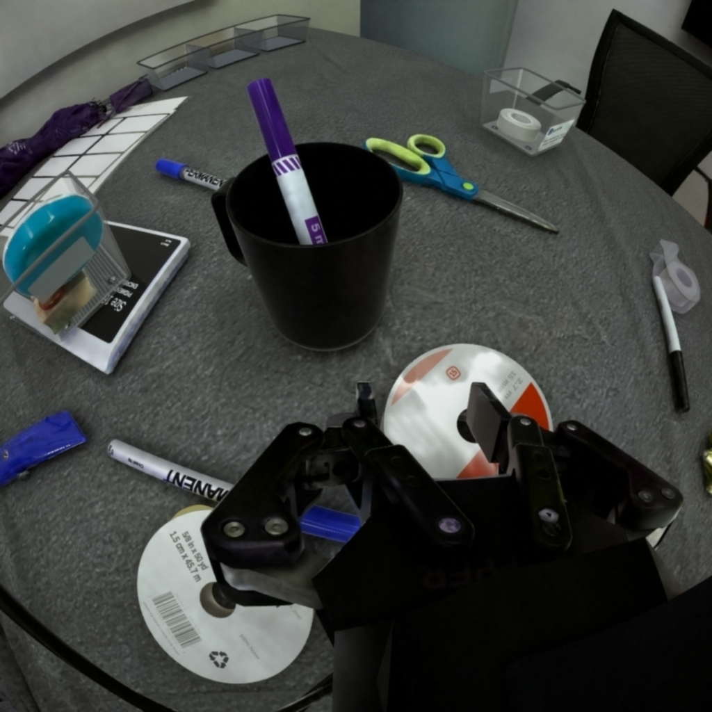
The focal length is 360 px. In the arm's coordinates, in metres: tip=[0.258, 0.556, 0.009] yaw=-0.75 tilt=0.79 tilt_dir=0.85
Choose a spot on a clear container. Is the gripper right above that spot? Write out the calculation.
Clear container: at (522, 101)
Going straight down, the gripper lands at: (415, 410)
Offset right in the picture ≈ 0.139 m
Offset up in the picture ≈ 0.320 m
Picture right, in the arm's axes = (cos(yaw), sin(yaw)) = (cos(-0.75), sin(-0.75)) = (0.732, -0.682)
Picture up, in the arm's axes = (-sin(yaw), cos(yaw)) = (0.682, 0.732)
Move = offset right × picture right + offset up × picture up = 0.139 × (0.732, -0.682) + 0.320 × (0.682, 0.732) = (0.320, 0.139) m
New position = tip + move = (0.258, 0.556) + (0.320, 0.139) = (0.578, 0.695) m
Distance to move = √(0.320² + 0.139²) = 0.349 m
Lined up (within 0.02 m)? 0.349 ≥ 0.02, so no
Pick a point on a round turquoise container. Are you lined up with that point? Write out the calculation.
Round turquoise container: at (62, 208)
Going straight down, the gripper lands at: (415, 410)
Offset right in the picture ≈ -0.209 m
Offset up in the picture ≈ 0.085 m
Picture right, in the arm's axes = (cos(yaw), sin(yaw)) = (cos(-0.75), sin(-0.75)) = (0.732, -0.682)
Picture up, in the arm's axes = (-sin(yaw), cos(yaw)) = (0.682, 0.732)
Move = offset right × picture right + offset up × picture up = -0.209 × (0.732, -0.682) + 0.085 × (0.682, 0.732) = (-0.095, 0.205) m
New position = tip + move = (0.258, 0.556) + (-0.095, 0.205) = (0.163, 0.761) m
Distance to move = √((-0.095)² + 0.205²) = 0.226 m
Lined up (within 0.02 m)? 0.226 ≥ 0.02, so no
